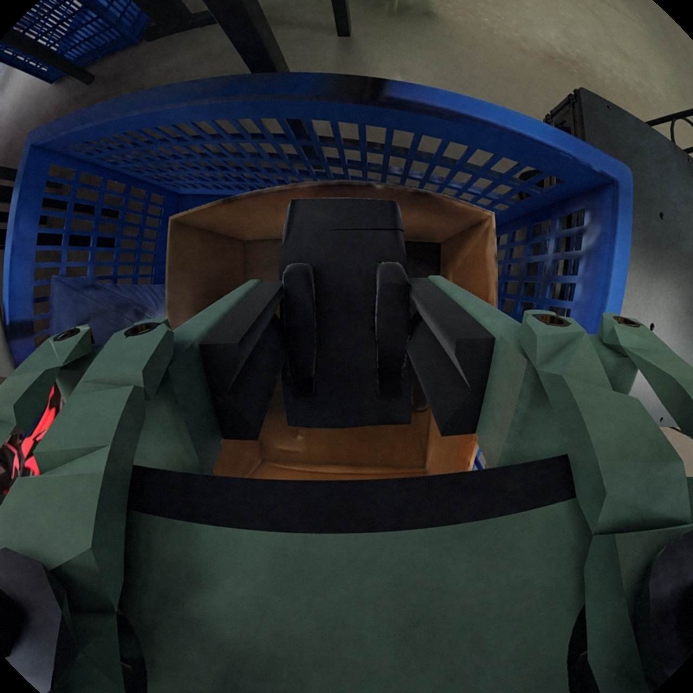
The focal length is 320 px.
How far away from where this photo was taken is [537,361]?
3.7 cm

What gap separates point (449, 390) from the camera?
6.3 centimetres

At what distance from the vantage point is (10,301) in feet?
0.97

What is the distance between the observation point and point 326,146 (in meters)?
0.35

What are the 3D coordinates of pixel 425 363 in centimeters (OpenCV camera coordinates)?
(2.0, 0.4, 7.8)

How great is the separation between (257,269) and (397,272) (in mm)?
429

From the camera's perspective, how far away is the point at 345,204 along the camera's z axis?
0.10 m

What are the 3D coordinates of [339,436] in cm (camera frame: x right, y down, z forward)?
(-1.1, 15.1, 52.2)

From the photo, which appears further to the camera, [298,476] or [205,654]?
[298,476]

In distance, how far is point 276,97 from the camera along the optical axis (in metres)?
0.23

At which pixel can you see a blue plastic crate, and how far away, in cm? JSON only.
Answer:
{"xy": [603, 203], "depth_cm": 23.2}

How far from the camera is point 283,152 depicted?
0.39 meters

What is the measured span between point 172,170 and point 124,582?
0.69 m

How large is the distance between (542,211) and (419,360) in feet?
1.42

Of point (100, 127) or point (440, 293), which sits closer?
point (440, 293)

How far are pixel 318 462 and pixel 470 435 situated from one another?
0.30 meters

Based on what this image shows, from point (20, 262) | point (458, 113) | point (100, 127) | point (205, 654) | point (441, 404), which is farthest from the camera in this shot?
point (20, 262)

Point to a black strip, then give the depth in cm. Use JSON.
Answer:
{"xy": [332, 299], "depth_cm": 9.8}

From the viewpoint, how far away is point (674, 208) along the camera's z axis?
0.971 feet
